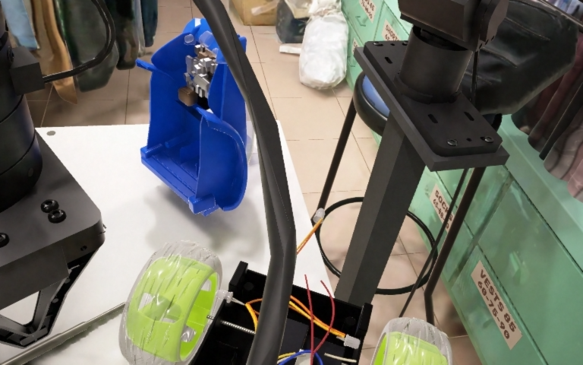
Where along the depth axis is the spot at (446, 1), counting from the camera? Around 39.4 cm.
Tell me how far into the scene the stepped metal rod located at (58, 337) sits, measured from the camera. Around 27.3 cm.
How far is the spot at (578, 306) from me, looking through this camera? Around 101.4 cm.
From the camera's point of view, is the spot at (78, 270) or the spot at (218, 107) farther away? The spot at (218, 107).
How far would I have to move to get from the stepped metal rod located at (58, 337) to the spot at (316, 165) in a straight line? Around 168.0 cm.
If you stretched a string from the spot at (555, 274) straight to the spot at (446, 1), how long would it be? Around 89.1 cm.
